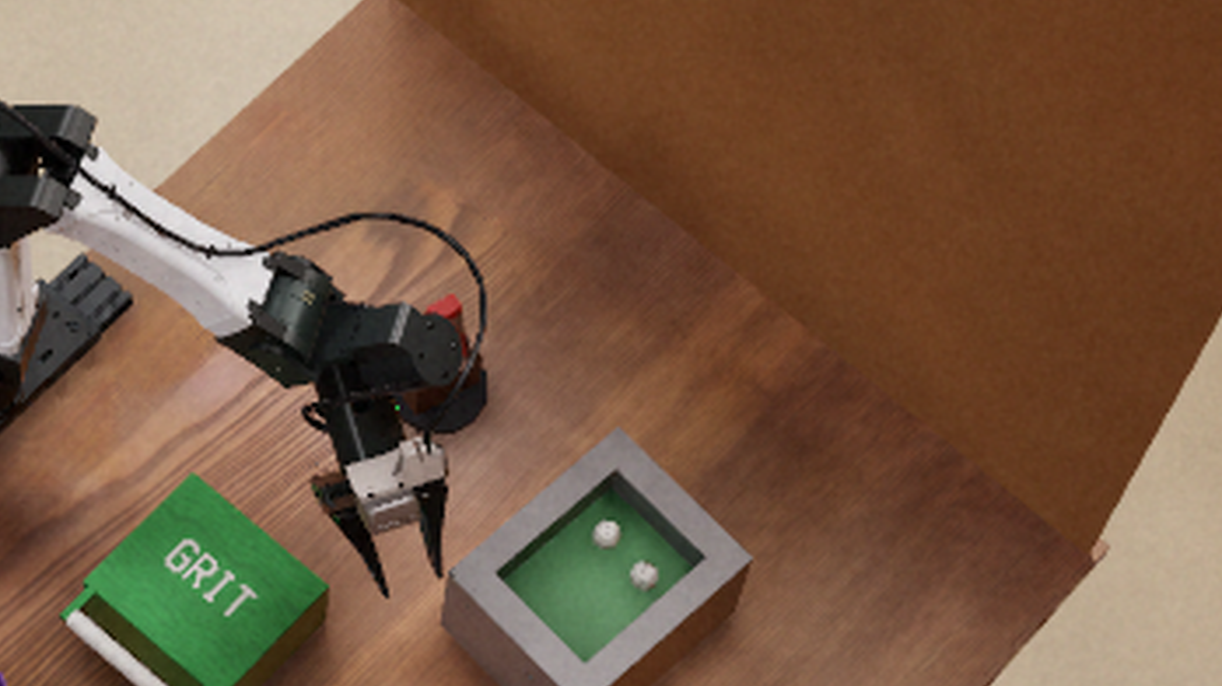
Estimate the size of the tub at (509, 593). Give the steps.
Real size ≈ 22.0 cm
Edges: (493, 678), (693, 500)
Apparent size = sqrt((693 - 493)^2 + (678 - 500)^2) = 268 px
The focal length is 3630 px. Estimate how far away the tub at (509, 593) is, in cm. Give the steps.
Depth = focal length * real size / apparent size = 3630 * 22.0 / 268 = 298.0 cm
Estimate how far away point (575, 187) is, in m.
3.195
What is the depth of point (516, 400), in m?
3.097
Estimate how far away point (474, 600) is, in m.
2.887
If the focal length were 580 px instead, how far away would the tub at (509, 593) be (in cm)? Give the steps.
Depth = focal length * real size / apparent size = 580 * 22.0 / 268 = 47.6 cm
